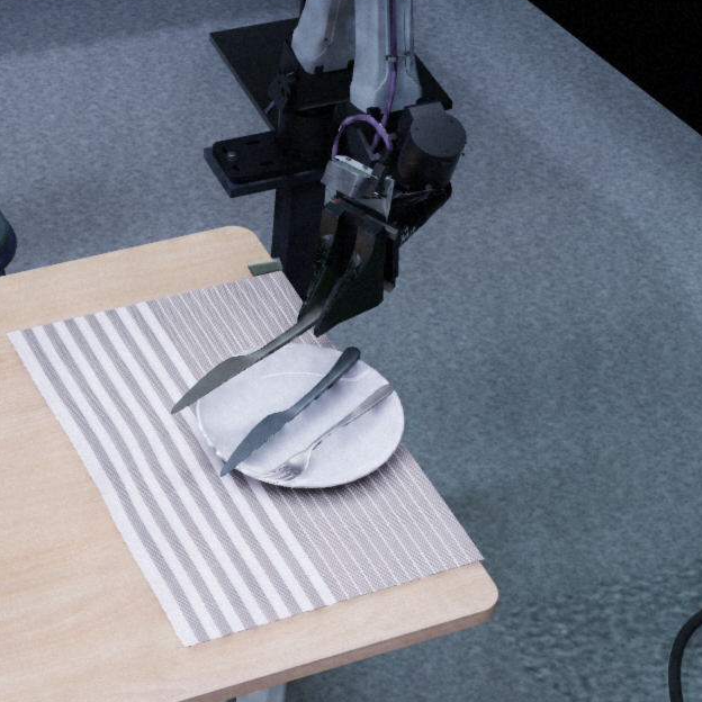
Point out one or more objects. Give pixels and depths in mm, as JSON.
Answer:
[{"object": "table knife", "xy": [213, 376], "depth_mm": 2284}, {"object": "silver fork", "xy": [296, 465], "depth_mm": 2286}]

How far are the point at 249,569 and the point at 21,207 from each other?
148.4cm

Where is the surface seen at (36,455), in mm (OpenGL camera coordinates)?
(-300, -99, -2287)

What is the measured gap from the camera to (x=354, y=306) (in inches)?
93.42

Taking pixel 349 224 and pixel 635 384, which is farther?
pixel 635 384

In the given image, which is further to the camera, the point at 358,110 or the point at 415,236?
the point at 415,236

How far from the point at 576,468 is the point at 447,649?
386 mm

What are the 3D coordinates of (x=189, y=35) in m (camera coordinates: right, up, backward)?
(-0.265, 0.519, -3.944)

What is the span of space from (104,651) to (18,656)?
7.5 centimetres

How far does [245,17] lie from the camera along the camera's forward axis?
4.00 m

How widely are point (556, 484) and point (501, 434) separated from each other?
115 mm

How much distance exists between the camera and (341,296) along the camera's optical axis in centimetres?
235.0

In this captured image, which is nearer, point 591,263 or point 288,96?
point 288,96

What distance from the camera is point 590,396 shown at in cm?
333.7

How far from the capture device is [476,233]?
359.8 centimetres

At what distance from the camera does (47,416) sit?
2.33 m

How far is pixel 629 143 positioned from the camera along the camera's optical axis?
3806 mm

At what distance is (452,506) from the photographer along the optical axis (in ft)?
10.33
